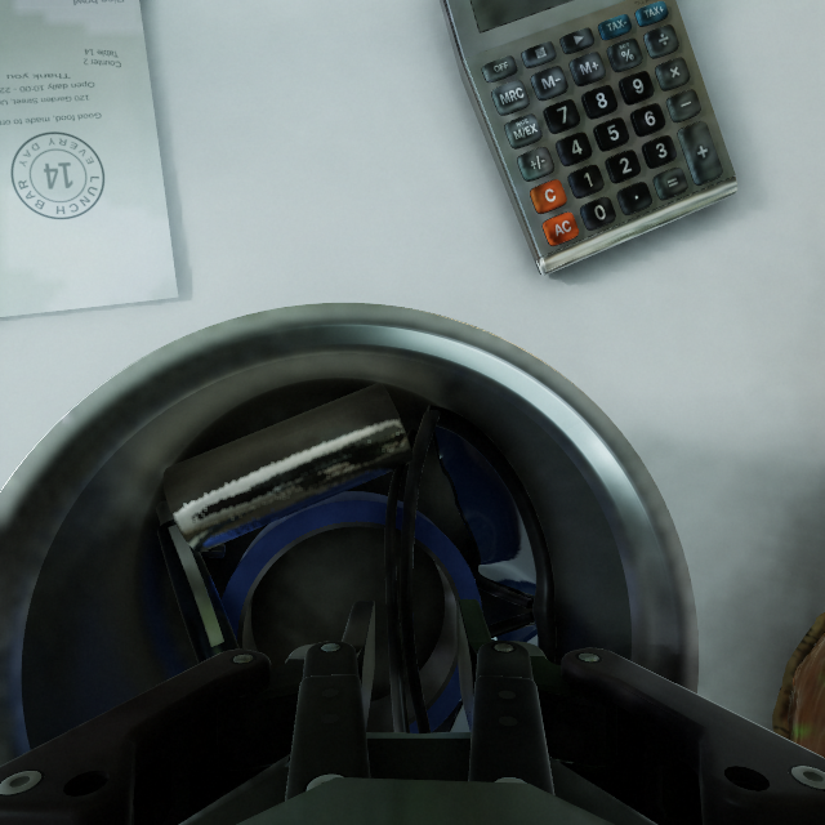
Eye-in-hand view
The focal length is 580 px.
Q: What is the projected distance from the fingertips to the silver cylinder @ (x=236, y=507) along the approach direction?
A: 1.3 cm
Q: up or down, end-effector frame, gripper line to point (x=16, y=349), how far
(A) down 9.2 cm (B) up 9.2 cm
A: B
Q: To get the tool pointing straight at the grey calculator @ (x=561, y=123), which way do I go and by how much?
(A) left 6.0 cm, down 18.7 cm (B) right 6.0 cm, down 18.7 cm (C) right 6.0 cm, up 18.7 cm (D) left 6.0 cm, up 18.7 cm
A: C
Q: depth from camera for the grey calculator
(A) 48.5 cm (B) 23.8 cm (C) 16.7 cm (D) 34.0 cm
A: B
Q: Sideways, where's the sunglasses @ (x=486, y=490) compared to the fingertips?
(A) right 2.7 cm (B) left 2.7 cm
A: A
Q: Please say whether the silver cylinder lies to the right of the robot's hand.
(A) Yes (B) No
A: B
Q: How far are you from point (x=824, y=335)? Measure from the fingertips.
(A) 11.0 cm (B) 53.0 cm (C) 24.2 cm (D) 5.0 cm
A: C
Q: Left or right of the gripper: point (x=16, y=349)?
(A) right (B) left
A: B
